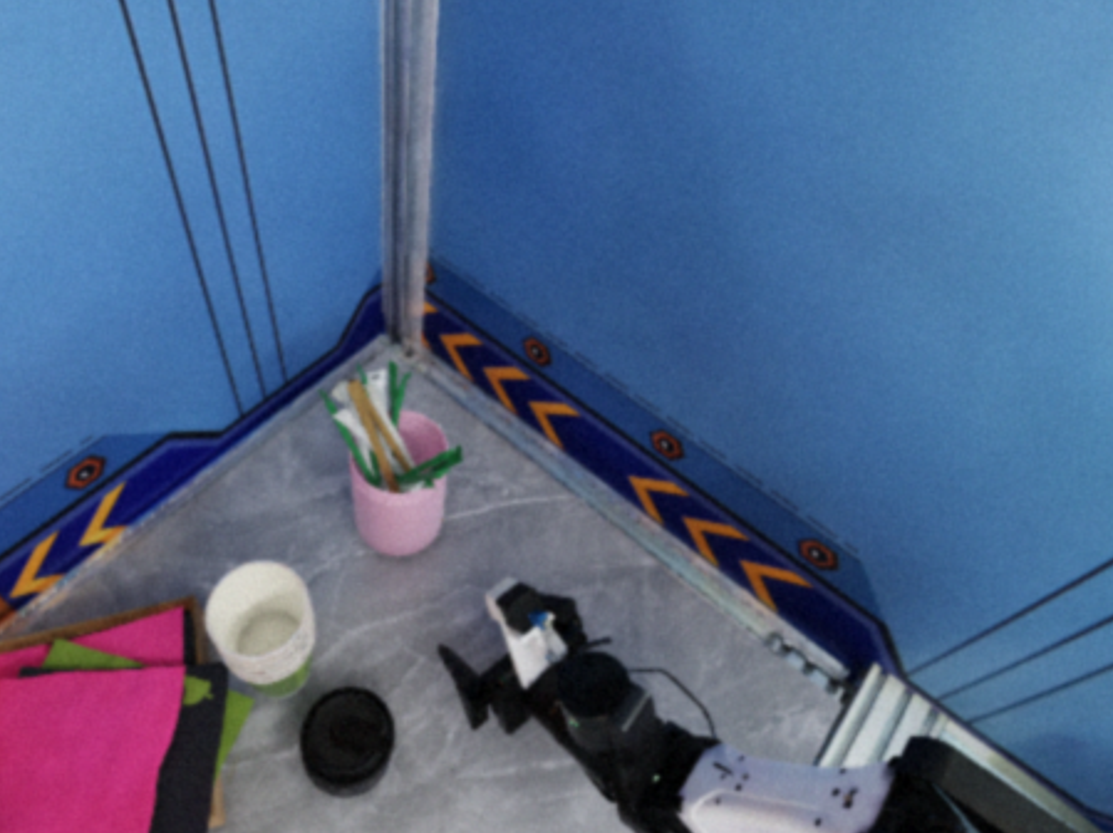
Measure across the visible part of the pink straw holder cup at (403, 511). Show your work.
Real size ≈ 10.5 cm
Edge pixels: (354, 499), (441, 520)
Size in pixels = √((441 - 354)² + (520 - 499)²) = 89 px
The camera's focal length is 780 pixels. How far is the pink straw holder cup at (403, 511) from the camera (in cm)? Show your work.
Distance = focal length · real size / size in pixels = 780 · 10.5 / 89 = 92.0 cm
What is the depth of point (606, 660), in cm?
61.9
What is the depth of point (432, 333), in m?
1.131
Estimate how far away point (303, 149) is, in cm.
79.5
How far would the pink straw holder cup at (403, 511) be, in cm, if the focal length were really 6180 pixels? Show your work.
Distance = focal length · real size / size in pixels = 6180 · 10.5 / 89 = 729.1 cm
